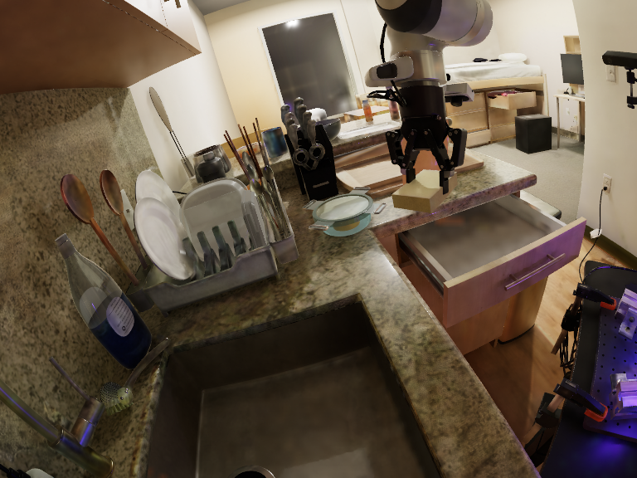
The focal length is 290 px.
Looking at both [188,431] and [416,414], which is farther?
[188,431]

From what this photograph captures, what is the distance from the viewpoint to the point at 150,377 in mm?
430

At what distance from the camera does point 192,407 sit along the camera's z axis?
1.615 feet

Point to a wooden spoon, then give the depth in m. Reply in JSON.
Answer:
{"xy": [74, 186], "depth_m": 0.411}

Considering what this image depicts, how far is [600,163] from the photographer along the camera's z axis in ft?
3.88

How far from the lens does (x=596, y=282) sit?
17.61 inches

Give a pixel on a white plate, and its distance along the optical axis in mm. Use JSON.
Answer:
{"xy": [167, 239], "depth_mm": 596}

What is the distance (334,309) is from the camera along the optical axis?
20.14 inches

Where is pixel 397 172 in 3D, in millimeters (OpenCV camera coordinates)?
(245, -206, 868)

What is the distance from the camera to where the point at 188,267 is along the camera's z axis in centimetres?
60.7

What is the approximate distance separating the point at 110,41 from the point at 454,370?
815 millimetres

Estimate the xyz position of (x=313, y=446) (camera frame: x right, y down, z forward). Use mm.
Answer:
(-9, 356, 416)

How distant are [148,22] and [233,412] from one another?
802mm

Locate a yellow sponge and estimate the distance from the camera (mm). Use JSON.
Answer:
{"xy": [425, 201], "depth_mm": 407}

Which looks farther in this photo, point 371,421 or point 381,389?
point 381,389

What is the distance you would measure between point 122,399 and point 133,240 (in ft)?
1.18

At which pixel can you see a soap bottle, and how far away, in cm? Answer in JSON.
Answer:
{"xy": [112, 304], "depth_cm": 42.3}

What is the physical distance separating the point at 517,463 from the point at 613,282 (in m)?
0.54

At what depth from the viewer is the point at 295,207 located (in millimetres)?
924

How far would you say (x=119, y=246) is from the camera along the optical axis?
0.62 m

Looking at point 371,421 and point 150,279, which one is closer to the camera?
point 371,421
